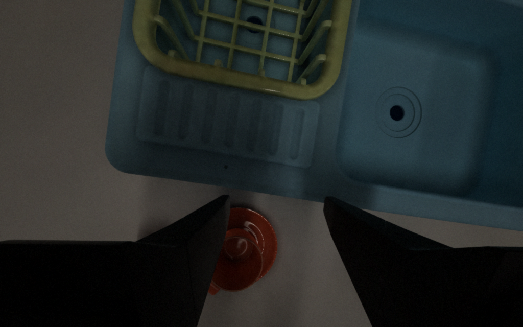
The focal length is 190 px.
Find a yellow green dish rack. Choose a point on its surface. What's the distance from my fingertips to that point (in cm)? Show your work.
Where the fingertips would meet: at (277, 204), depth ≈ 10.9 cm
Yellow green dish rack: at (331, 65), depth ≈ 13.2 cm
Ahead = object depth - fingertip depth = 13.2 - 10.9 = 2.3 cm
Right of the fingertips ≈ 4.1 cm
Down from the fingertips ≈ -9.3 cm
Total distance = sqrt(ahead^2 + right^2 + down^2) = sqrt(2.3^2 + 4.1^2 + (-9.3)^2) = 10.4 cm
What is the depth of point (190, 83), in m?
0.13
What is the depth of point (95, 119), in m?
0.22
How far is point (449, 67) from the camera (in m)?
0.21
